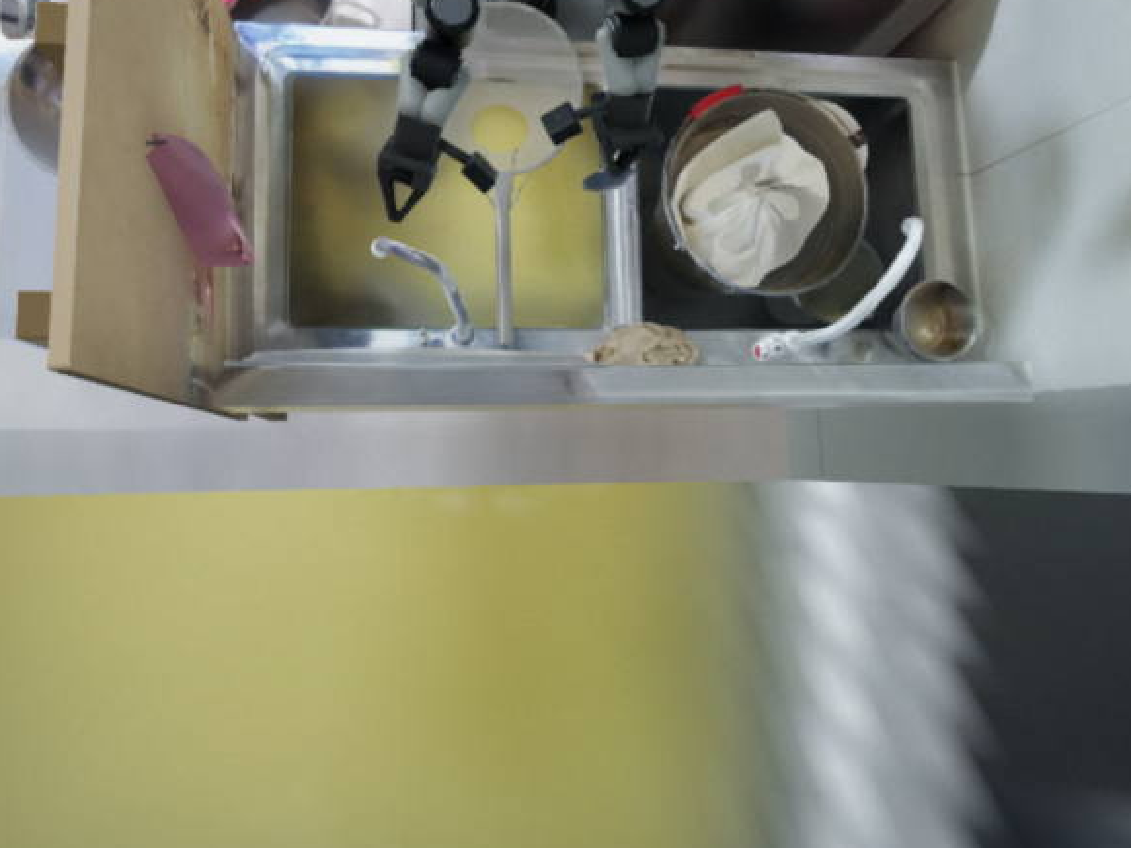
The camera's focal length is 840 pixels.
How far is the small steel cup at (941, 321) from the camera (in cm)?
137.6
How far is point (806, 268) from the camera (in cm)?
134.4
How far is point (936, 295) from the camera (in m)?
1.38
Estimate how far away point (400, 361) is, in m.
0.84
